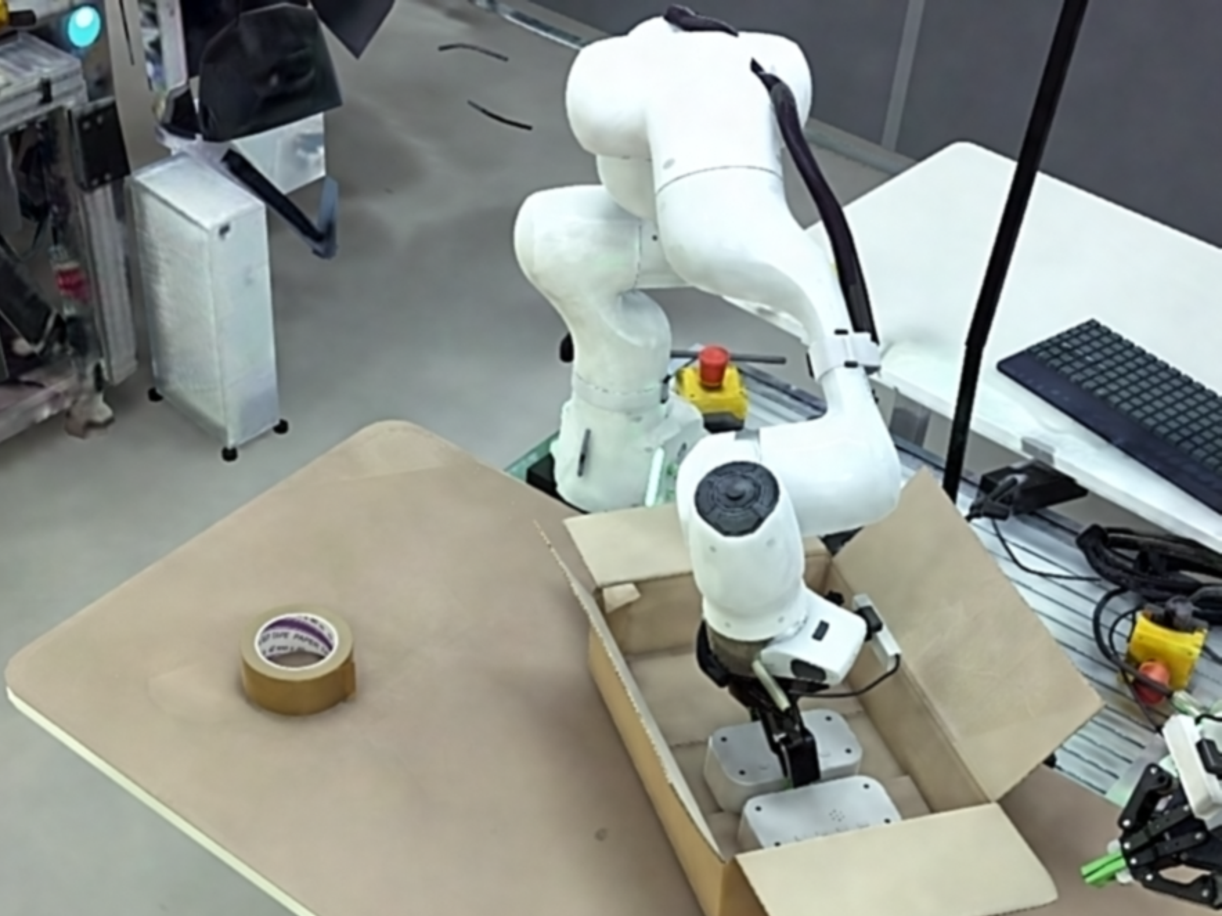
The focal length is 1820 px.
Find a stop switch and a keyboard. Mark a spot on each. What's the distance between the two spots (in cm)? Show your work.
Stop switch: at (1174, 652), depth ≈ 197.0 cm
Keyboard: at (1150, 418), depth ≈ 222.7 cm
Offset across the image ≈ 30.1 cm
Depth offset = 222.7 - 197.0 = 25.7 cm
Straight-line distance = √(offset across the image² + depth offset²) = √(30.1² + 25.7²) = 39.6 cm
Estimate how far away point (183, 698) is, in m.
1.765
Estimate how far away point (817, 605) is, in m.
1.534
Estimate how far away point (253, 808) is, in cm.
166.6
